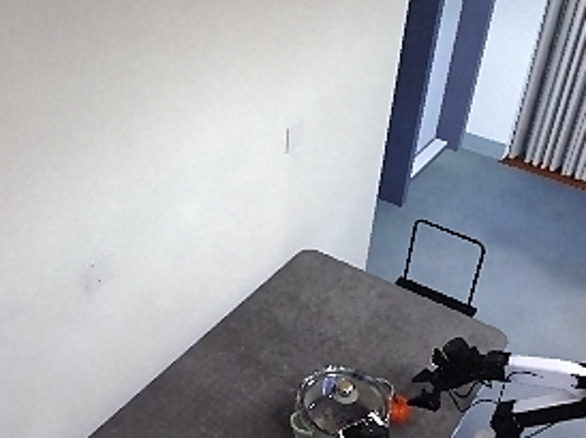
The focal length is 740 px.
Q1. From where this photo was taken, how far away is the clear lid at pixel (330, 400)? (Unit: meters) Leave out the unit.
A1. 1.87

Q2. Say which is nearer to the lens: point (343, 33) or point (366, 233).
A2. point (343, 33)

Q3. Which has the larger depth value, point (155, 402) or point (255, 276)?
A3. point (255, 276)

